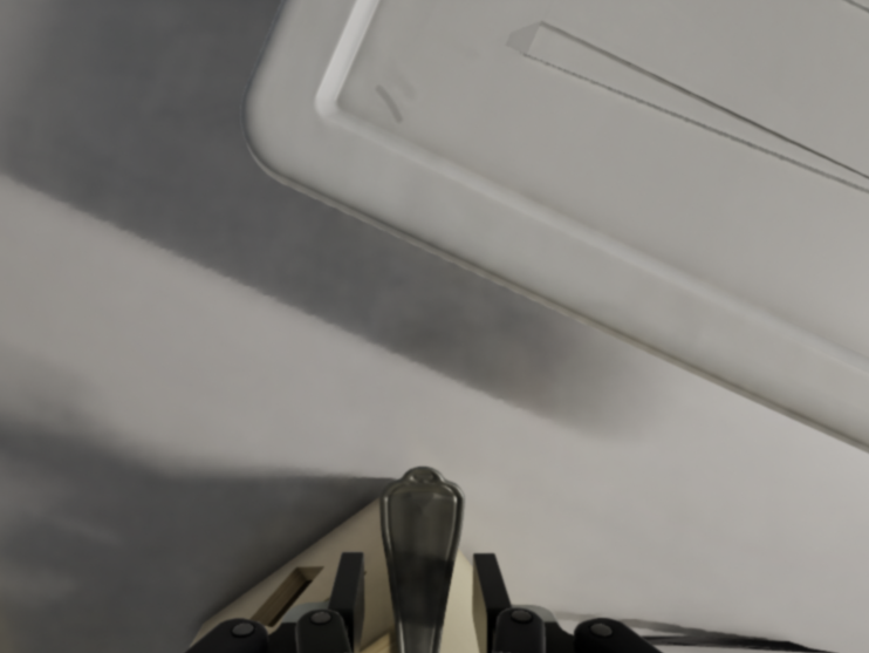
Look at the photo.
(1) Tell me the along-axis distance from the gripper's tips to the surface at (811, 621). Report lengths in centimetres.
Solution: Approximately 13.2cm.
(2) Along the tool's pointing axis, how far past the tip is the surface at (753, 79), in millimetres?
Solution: Approximately 14mm.
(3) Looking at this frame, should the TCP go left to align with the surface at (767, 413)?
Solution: No.
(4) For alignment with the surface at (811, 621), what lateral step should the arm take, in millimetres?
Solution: Right by 219mm.
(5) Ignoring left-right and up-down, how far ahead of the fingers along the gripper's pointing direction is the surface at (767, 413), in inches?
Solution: Approximately 5.2in.
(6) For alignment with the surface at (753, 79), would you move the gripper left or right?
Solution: Right.
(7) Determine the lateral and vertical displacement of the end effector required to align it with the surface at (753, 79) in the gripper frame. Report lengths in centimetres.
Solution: Right by 10.8cm, up by 16.1cm.
